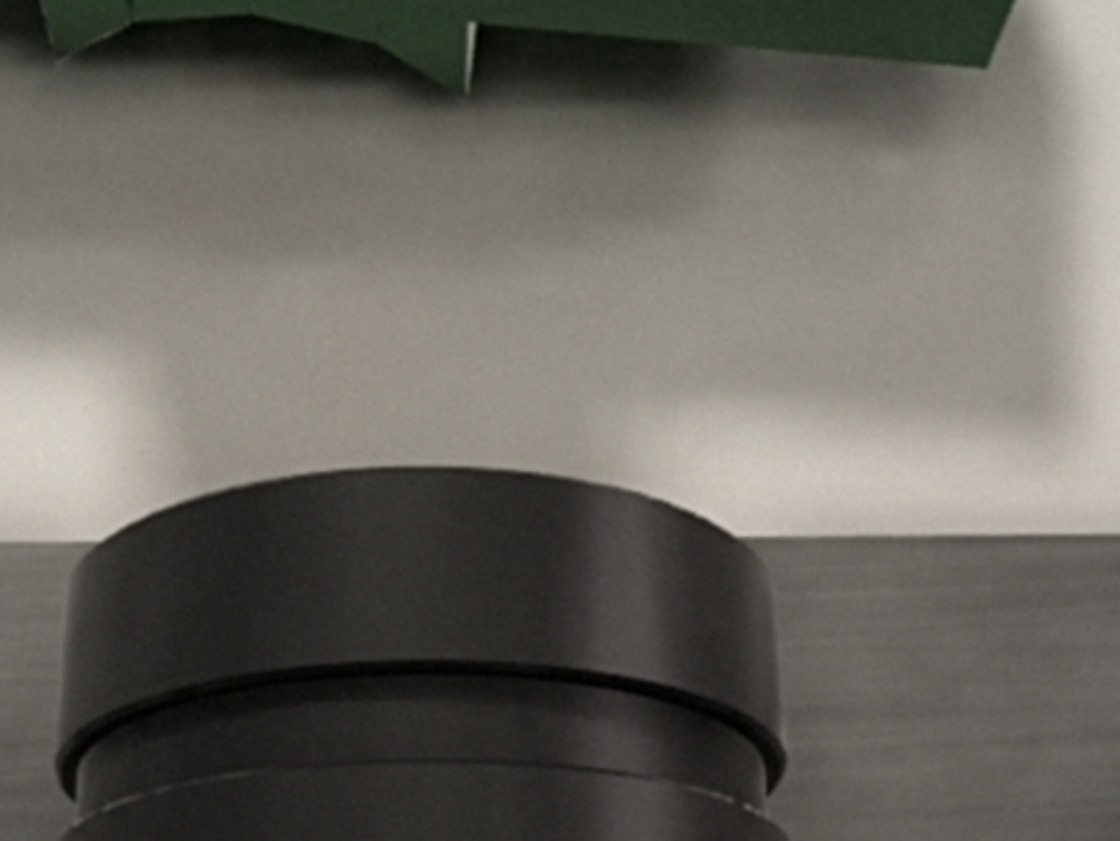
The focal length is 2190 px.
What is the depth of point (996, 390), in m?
0.20
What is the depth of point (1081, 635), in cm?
18.4
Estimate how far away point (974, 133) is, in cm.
21.3
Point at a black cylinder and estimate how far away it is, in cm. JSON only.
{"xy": [335, 797], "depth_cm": 11.9}
